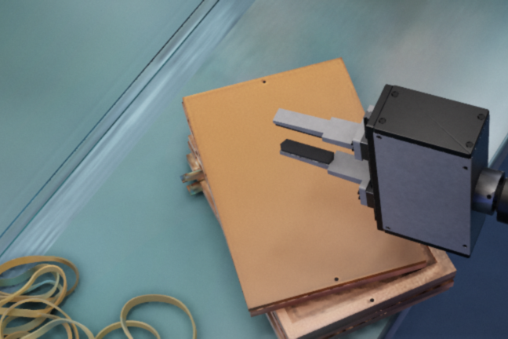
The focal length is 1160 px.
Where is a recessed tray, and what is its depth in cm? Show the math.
Location: (400, 271)
Opposite edges: (250, 314), (426, 264)
Span in the image = sqrt((426 - 250)^2 + (314 - 264)^2) = 183 px
True span ≈ 16.9 cm
Distance = focal length * true span / span in the image = 1160 * 16.9 / 183 = 107.1 cm
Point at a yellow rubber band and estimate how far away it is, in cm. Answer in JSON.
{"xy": [34, 334], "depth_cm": 108.2}
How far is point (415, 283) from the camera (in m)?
1.07
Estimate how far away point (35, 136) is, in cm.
123.6
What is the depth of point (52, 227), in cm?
116.7
